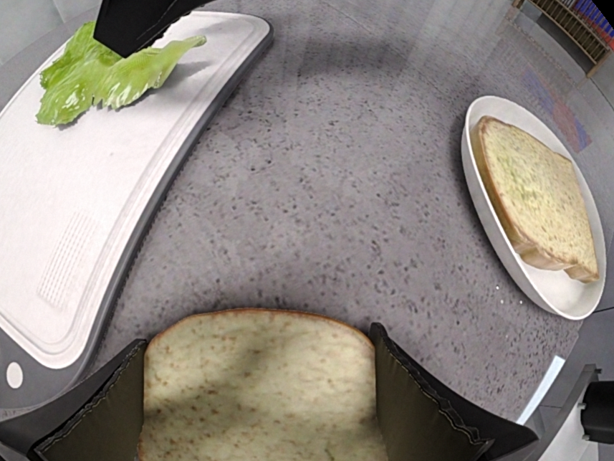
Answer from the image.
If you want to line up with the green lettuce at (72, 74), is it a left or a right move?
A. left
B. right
A. left
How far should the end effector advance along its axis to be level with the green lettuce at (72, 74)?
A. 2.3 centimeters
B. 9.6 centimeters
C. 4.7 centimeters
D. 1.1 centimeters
B. 9.6 centimeters
